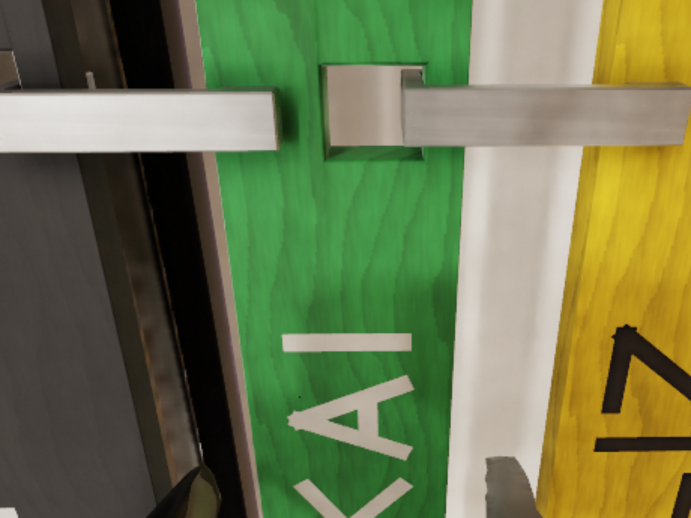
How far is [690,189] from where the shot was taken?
89 millimetres

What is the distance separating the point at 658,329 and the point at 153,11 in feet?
0.443

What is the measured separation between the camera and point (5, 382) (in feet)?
0.363

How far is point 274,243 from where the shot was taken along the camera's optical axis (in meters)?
0.095

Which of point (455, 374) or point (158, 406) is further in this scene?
point (455, 374)

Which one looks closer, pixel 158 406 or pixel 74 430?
pixel 74 430

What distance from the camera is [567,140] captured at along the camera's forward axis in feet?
0.270

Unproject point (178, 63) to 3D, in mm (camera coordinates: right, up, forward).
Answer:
(-44, 52, 168)

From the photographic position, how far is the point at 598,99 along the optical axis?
8.0cm

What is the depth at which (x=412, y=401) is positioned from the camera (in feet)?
0.353

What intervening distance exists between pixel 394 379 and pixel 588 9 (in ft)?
1.479

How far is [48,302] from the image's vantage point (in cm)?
10.3

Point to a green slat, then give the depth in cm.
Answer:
(338, 391), 10.7 cm

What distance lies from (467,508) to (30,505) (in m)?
0.701

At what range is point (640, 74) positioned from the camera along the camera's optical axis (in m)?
0.082

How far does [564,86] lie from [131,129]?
5.8cm

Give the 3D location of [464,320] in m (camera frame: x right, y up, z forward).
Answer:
(0.120, -0.062, 0.605)

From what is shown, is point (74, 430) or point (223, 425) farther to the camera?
point (223, 425)
